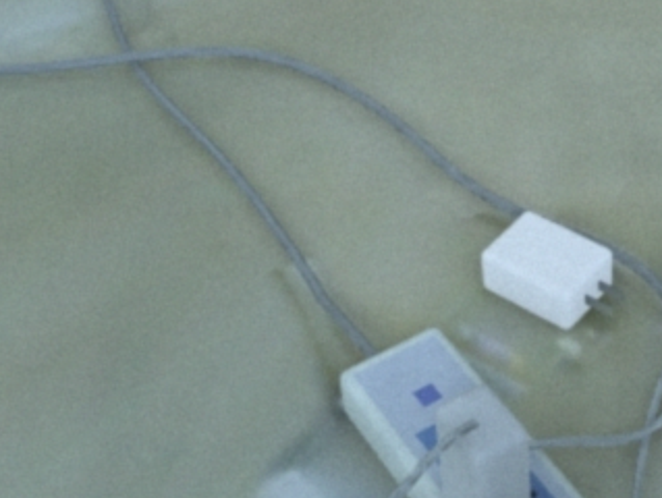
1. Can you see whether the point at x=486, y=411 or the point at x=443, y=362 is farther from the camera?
The point at x=443, y=362.
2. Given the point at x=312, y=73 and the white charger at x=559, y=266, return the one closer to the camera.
The white charger at x=559, y=266.
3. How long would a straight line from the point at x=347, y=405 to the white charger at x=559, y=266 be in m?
0.128 metres.
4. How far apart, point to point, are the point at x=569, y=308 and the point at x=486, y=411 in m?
0.154 metres.
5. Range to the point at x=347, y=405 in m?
0.707 metres.
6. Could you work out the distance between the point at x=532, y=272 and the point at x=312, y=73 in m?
0.240 metres.
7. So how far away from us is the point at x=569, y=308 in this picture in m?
0.728 metres.
